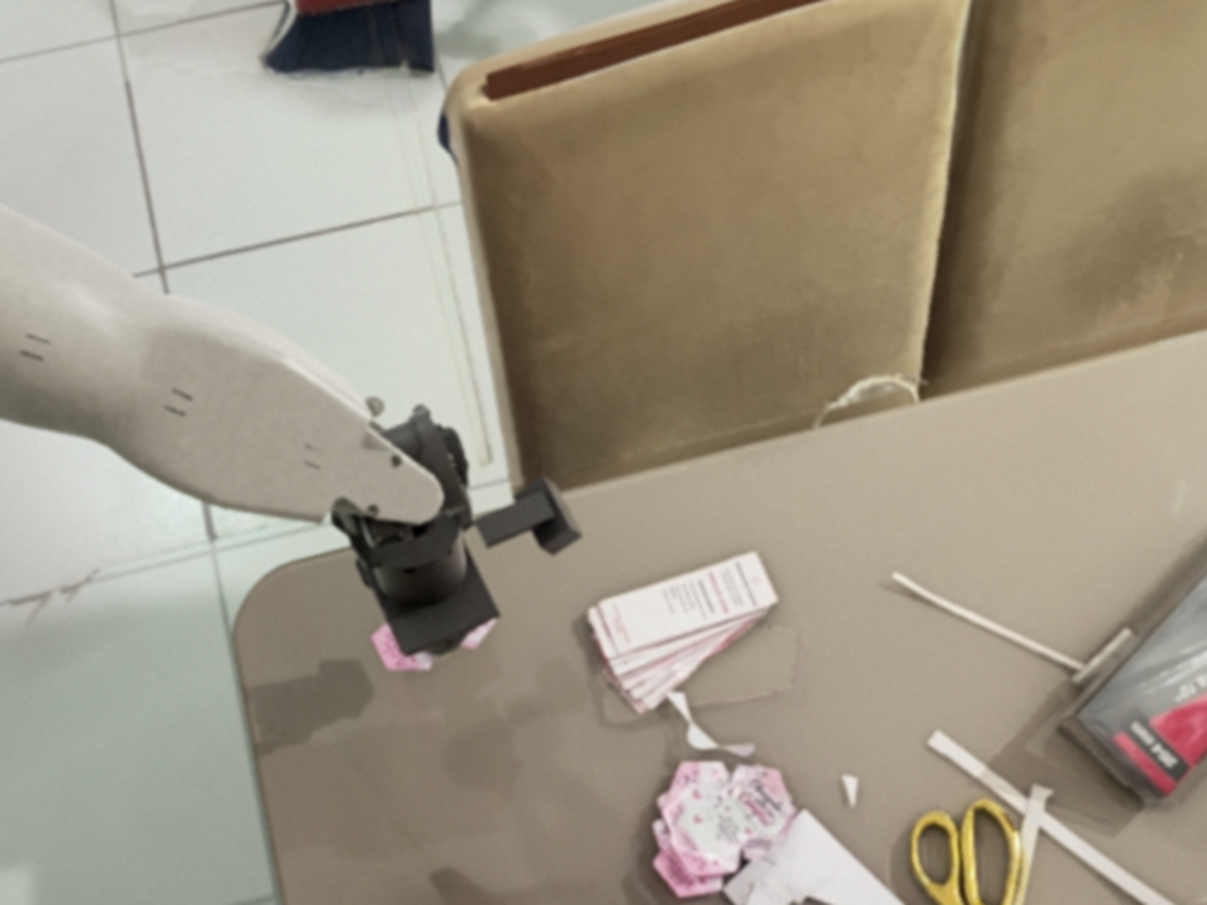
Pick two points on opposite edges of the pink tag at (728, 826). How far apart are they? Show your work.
Real size: about 8.3 cm
Opposite edges: (682, 860), (779, 790)
Apparent size = sqrt((779 - 682)^2 + (860 - 790)^2) = 120 px
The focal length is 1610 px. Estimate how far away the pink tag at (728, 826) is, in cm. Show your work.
Distance = focal length * real size / apparent size = 1610 * 8.3 / 120 = 111.4 cm
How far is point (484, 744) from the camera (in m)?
1.124
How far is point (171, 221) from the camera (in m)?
2.410
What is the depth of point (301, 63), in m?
2.507
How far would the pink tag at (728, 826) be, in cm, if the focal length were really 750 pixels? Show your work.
Distance = focal length * real size / apparent size = 750 * 8.3 / 120 = 51.9 cm
